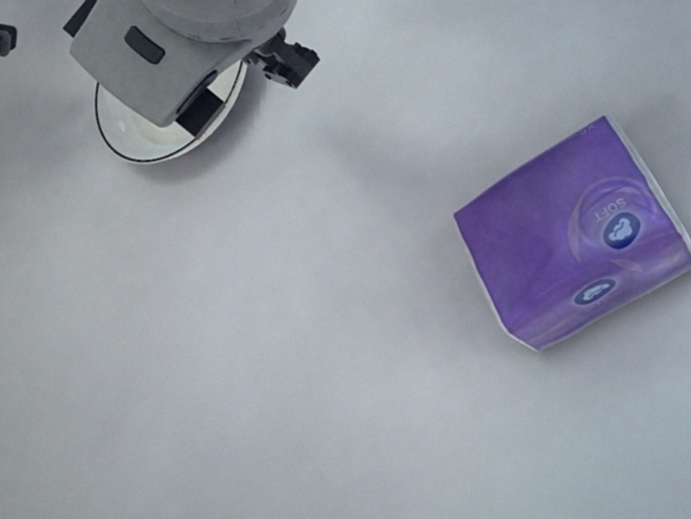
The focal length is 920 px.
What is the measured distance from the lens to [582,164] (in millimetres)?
569

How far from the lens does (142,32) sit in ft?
1.54

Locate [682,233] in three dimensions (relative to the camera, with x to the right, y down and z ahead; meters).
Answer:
(0.198, -0.015, 0.533)

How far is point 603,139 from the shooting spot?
56.8 cm

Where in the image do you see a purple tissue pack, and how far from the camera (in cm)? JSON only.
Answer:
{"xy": [538, 236], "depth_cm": 57.2}

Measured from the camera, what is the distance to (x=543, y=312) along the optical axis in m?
0.57

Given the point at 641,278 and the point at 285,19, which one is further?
the point at 641,278

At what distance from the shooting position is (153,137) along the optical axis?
869 mm

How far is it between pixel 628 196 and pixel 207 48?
0.26 m

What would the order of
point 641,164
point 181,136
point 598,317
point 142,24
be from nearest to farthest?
point 142,24 → point 641,164 → point 598,317 → point 181,136

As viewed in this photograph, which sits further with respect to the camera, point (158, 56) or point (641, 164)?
point (641, 164)

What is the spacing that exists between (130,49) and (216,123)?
1.097ft

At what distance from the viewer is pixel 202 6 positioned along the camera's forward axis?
38.7 centimetres

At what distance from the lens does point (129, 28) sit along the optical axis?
469 millimetres

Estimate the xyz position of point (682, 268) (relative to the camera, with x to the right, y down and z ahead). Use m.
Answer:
(0.211, 0.005, 0.570)

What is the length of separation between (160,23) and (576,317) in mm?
313

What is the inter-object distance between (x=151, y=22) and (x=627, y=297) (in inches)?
13.20

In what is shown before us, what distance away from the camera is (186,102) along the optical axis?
48.6cm
